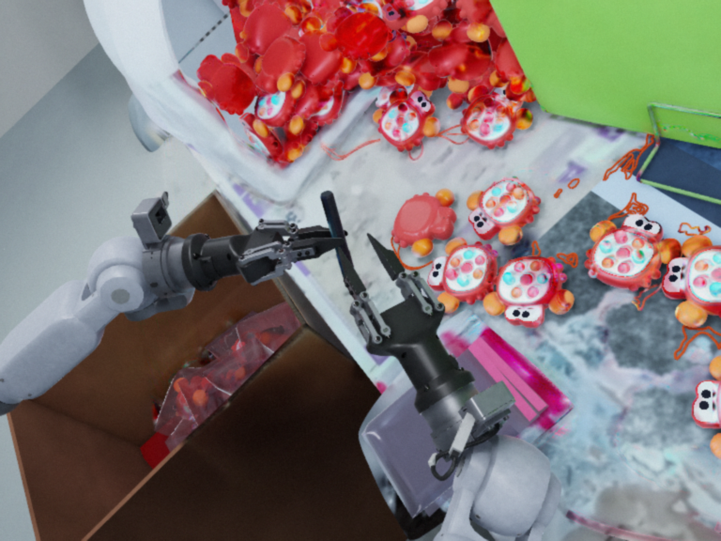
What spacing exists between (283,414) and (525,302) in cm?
44.4

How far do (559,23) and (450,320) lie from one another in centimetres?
40.2

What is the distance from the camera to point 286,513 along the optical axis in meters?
1.30

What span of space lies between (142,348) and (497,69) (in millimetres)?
883

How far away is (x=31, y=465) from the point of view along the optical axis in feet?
4.04

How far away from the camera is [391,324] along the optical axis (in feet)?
2.46

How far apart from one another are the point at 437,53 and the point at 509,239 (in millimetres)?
338

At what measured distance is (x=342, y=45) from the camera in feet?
3.46

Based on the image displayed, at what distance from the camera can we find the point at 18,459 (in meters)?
1.23

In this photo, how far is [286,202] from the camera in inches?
49.47

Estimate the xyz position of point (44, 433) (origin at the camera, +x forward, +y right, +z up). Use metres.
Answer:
(1.338, -0.593, -0.306)

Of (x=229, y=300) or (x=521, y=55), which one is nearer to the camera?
(x=521, y=55)

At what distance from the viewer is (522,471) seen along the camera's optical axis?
67.1cm

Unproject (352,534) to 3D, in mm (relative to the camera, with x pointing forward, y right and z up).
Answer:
(1465, -16, -544)

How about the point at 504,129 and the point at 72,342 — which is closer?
the point at 72,342

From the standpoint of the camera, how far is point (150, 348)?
1.46m

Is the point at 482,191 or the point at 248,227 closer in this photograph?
the point at 482,191
